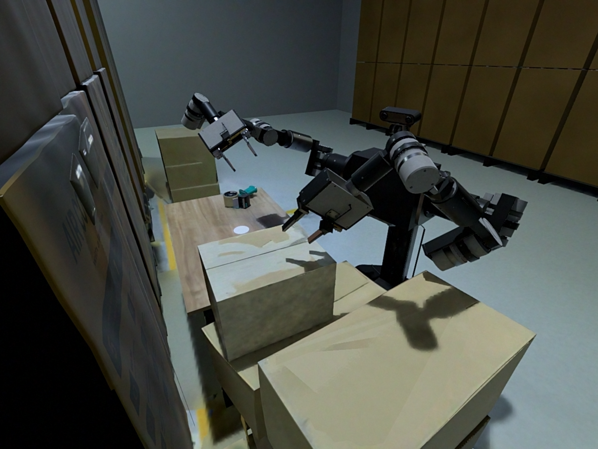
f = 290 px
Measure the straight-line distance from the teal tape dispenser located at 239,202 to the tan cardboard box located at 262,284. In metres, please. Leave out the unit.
1.099

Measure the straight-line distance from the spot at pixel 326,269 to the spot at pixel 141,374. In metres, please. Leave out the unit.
0.458

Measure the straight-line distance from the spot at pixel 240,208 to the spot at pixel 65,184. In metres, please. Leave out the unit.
1.235

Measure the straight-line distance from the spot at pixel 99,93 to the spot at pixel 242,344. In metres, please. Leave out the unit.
1.650

